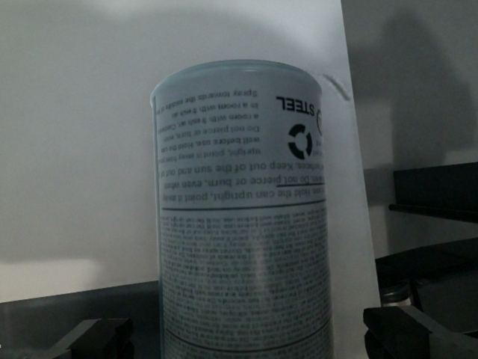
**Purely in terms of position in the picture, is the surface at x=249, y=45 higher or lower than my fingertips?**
higher

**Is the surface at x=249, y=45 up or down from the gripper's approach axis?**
up

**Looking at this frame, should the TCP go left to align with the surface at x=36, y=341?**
yep

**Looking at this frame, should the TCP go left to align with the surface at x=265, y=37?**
nope

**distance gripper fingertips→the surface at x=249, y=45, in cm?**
13.6

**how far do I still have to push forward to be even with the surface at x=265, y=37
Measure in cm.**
4.9

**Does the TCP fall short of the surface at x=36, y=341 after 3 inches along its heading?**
nope

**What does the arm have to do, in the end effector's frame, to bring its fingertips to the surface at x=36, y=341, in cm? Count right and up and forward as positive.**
-11.0, -3.2, 4.6

